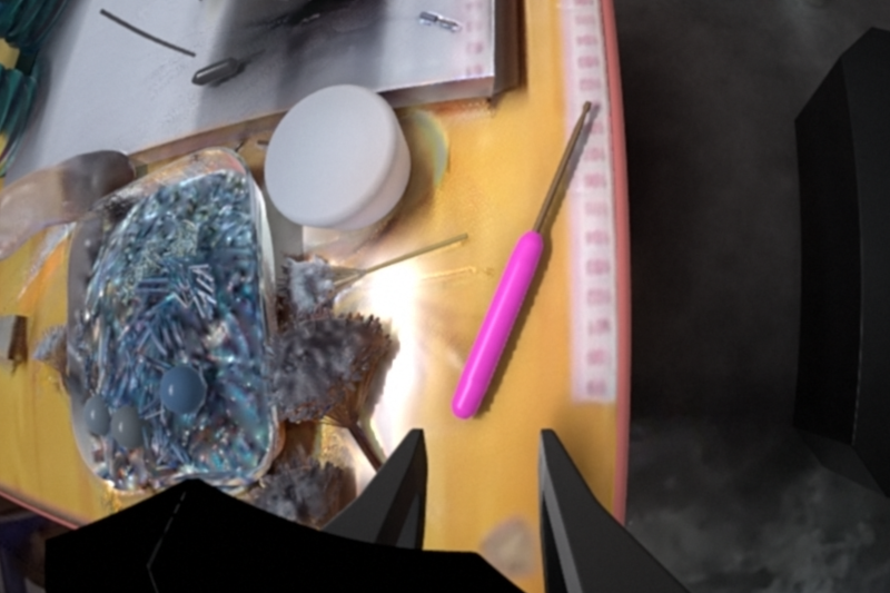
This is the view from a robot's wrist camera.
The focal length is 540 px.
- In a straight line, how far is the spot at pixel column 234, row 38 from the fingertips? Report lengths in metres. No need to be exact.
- about 0.21 m
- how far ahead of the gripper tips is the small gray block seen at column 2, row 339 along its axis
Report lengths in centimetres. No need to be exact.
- about 9 cm
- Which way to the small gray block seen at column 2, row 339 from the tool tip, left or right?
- left
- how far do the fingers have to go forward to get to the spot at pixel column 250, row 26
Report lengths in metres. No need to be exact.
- about 0.15 m
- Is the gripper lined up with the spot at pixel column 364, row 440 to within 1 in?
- no
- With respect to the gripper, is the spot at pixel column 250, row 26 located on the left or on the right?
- left
